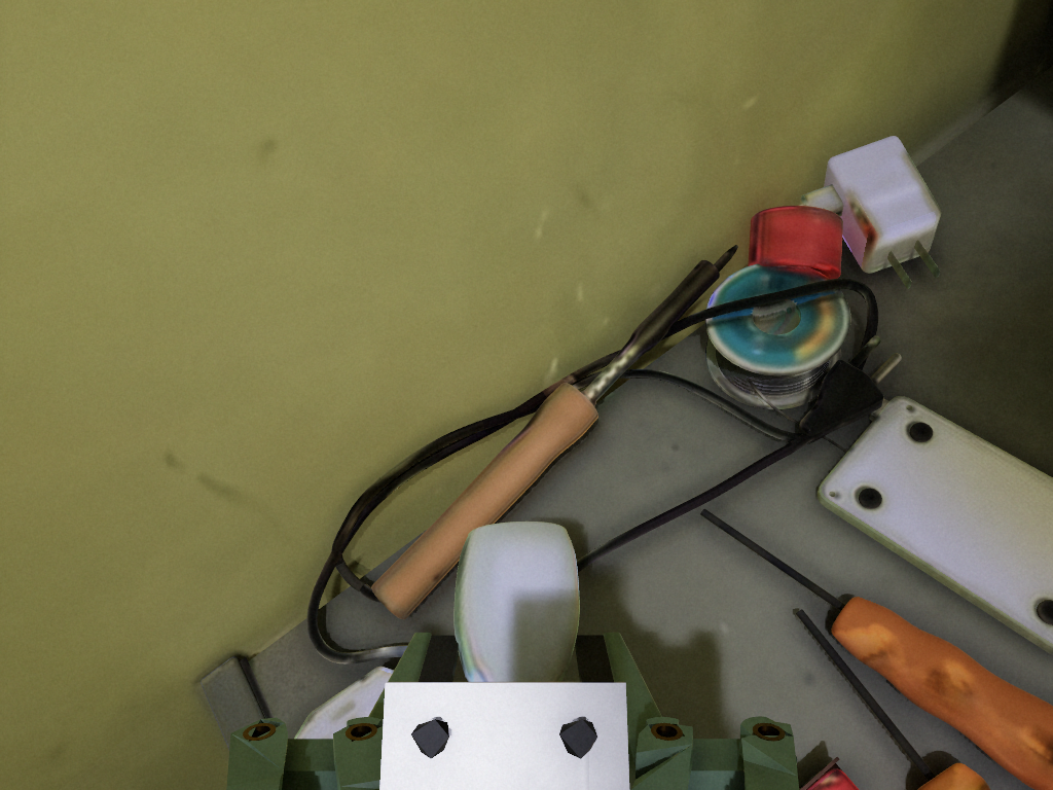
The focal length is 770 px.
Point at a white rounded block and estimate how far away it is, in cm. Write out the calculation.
Location: (497, 615)
Opposite edges: (454, 601), (579, 601)
Size in the image = 579 − 454 = 125 px
Actual size ≈ 3.3 cm
Distance = focal length × actual size / size in the image = 770 × 3.3 / 125 = 20.3 cm
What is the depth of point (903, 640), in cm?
25.3
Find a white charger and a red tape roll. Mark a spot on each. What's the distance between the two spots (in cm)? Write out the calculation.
White charger: at (879, 208), depth ≈ 32.6 cm
Red tape roll: at (807, 236), depth ≈ 32.1 cm
Difference across the image ≈ 3.5 cm
Depth difference = 32.6 − 32.1 = 0.5 cm
Distance = √(difference across the image² + depth difference²) = √(3.5² + 0.5²) = 3.5 cm
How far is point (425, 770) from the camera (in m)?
0.084
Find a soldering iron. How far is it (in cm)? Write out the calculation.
Location: (464, 512)
Opposite edges: (383, 604), (711, 263)
Size in the image = √((711 − 383)² + (604 − 263)²) = 473 px
Actual size ≈ 19.5 cm
Distance = focal length × actual size / size in the image = 770 × 19.5 / 473 = 31.7 cm
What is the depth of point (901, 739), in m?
0.247
